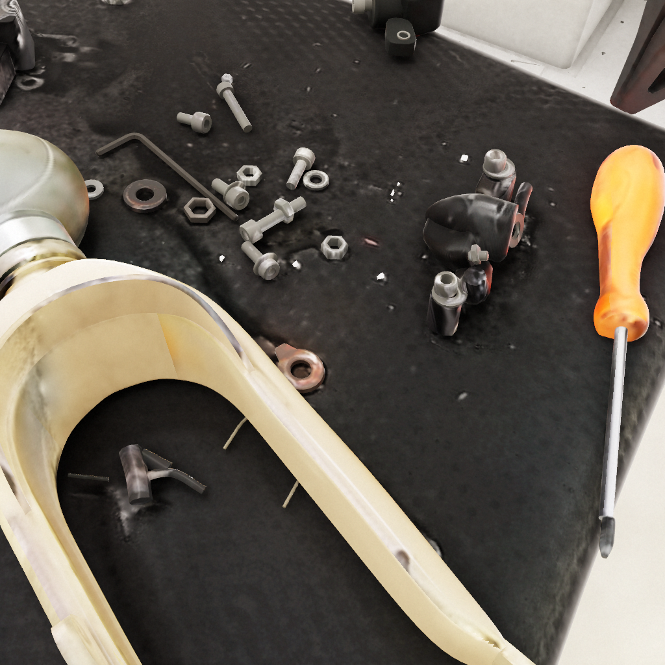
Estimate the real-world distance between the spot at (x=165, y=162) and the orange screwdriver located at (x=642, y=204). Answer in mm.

220

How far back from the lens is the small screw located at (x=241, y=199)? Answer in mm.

368

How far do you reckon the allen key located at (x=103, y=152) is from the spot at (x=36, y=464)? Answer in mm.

175

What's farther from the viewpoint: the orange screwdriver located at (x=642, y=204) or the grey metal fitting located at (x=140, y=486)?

orange screwdriver

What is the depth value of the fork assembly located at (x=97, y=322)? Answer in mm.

271

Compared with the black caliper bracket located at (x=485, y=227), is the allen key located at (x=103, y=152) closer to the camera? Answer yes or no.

No

